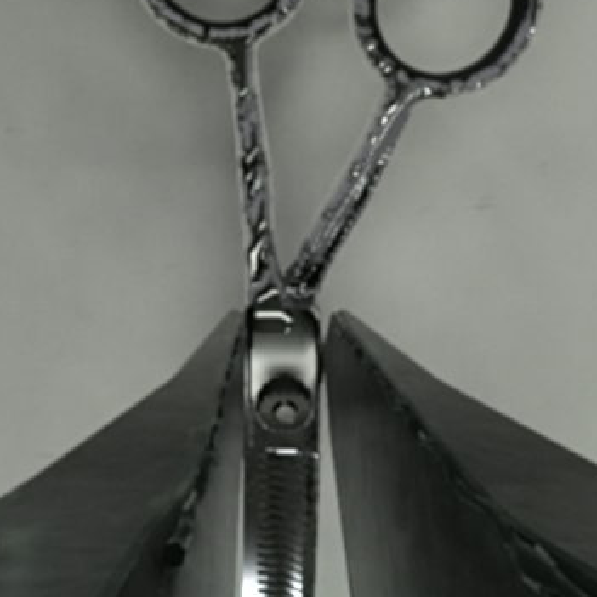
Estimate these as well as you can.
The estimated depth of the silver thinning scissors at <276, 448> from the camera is 0.116m.
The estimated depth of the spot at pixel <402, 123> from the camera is 0.095m.
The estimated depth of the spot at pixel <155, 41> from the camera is 0.126m.
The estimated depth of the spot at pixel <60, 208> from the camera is 0.141m.
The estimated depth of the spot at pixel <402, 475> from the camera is 0.068m.
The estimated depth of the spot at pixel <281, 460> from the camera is 0.119m.
